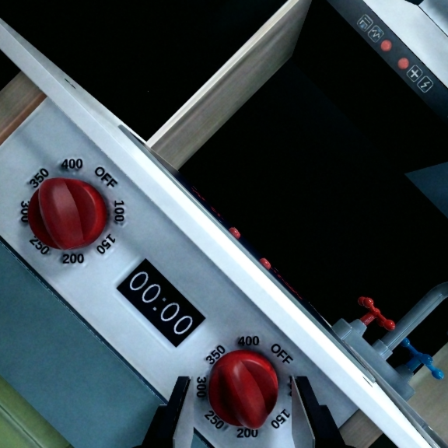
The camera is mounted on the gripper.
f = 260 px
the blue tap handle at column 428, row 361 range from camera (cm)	32.1
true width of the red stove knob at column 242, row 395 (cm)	3.7
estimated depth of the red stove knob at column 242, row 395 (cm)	12.9
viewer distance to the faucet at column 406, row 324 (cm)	34.1
